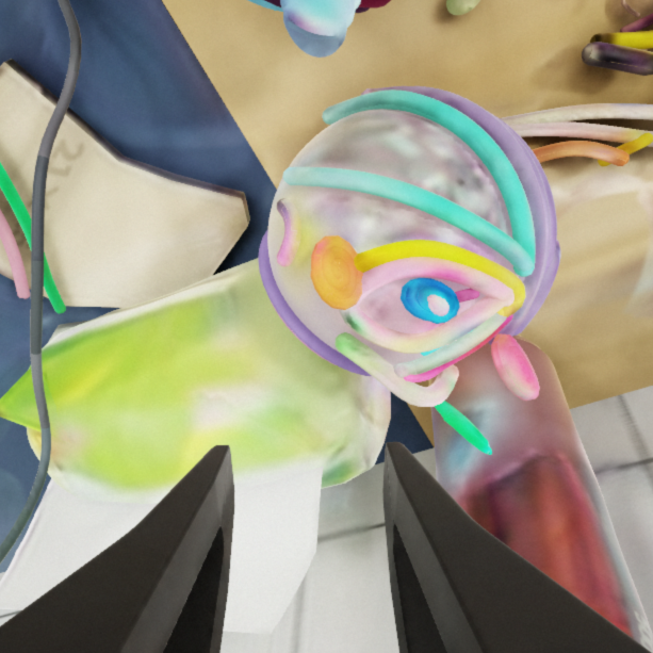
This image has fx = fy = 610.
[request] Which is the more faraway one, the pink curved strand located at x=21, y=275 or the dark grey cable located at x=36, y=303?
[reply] pink curved strand
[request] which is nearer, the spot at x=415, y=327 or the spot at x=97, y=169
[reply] spot at x=415, y=327
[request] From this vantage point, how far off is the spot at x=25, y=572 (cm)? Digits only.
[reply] 29.2
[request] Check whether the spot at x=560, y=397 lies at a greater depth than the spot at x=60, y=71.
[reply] Yes.
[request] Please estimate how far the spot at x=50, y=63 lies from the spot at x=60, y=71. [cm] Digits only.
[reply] 0.5
